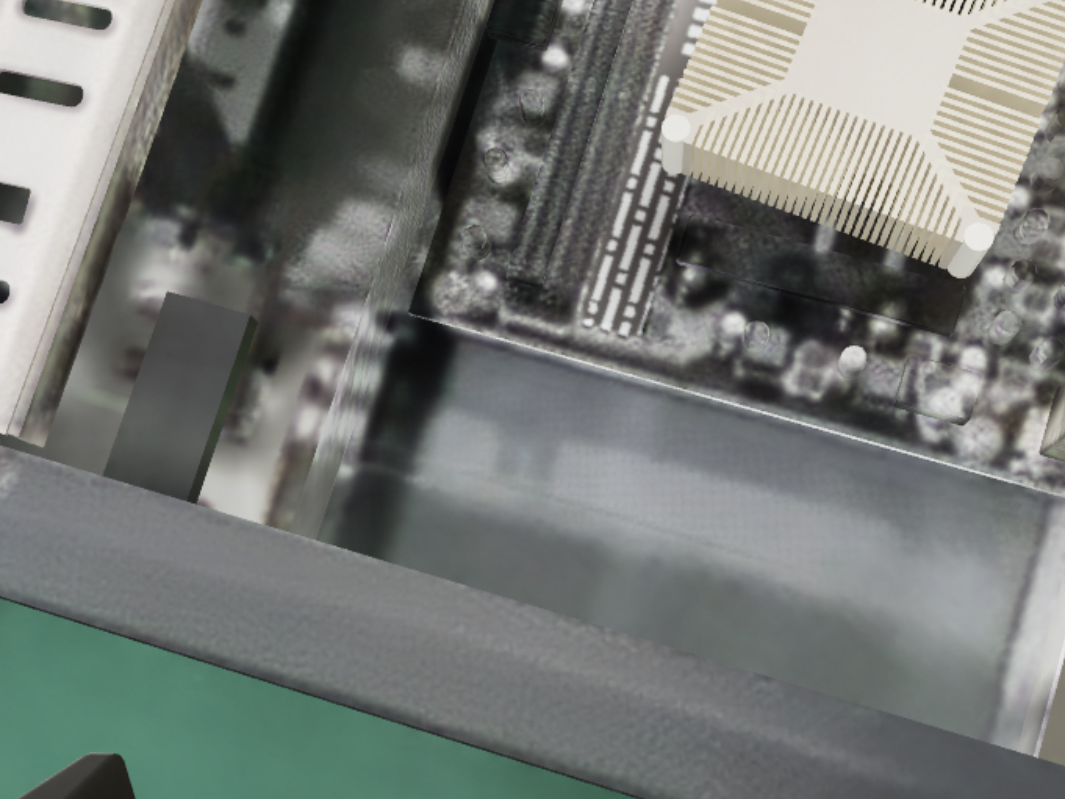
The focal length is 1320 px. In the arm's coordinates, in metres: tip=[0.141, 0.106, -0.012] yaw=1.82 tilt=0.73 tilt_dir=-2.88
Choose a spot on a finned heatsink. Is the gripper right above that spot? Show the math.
Finned heatsink: pixel (813, 110)
Where the gripper would land: (638, 773)
Error right in the picture: about 0.037 m
Error up in the picture: about 0.141 m
Picture right, in the arm's axes = (cos(yaw), sin(yaw)) = (cos(1.82), sin(1.82)) = (-0.247, 0.969)
Picture up, in the arm's axes = (-sin(yaw), cos(yaw)) = (-0.969, -0.247)
Move = error right * picture right + error up * picture up = 0.037 * (-0.247, 0.969) + 0.141 * (-0.969, -0.247) = (-0.146, 0.001) m
Goal = tip + move = (0.141, 0.106) + (-0.146, 0.001) = (-0.005, 0.107) m
Length of the move = sqrt((-0.146)^2 + 0.001^2) = 0.146 m
Lined up (within 0.02 m)? 0.146 >= 0.02, so no
